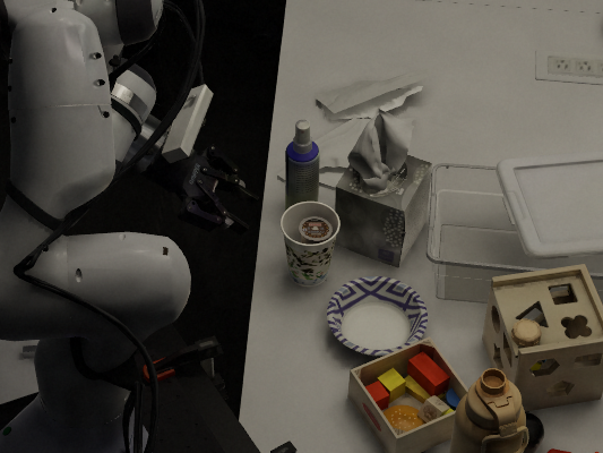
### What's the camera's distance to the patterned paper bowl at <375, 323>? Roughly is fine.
It's roughly 2.3m from the lens.

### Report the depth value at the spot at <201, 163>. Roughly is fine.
Roughly 2.3m.

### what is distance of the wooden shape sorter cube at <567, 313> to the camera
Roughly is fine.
It's about 2.2m away.

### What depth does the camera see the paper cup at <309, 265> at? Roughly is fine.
It's roughly 2.3m from the lens.

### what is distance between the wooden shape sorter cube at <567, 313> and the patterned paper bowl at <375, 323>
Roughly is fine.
I'd say 0.3m.

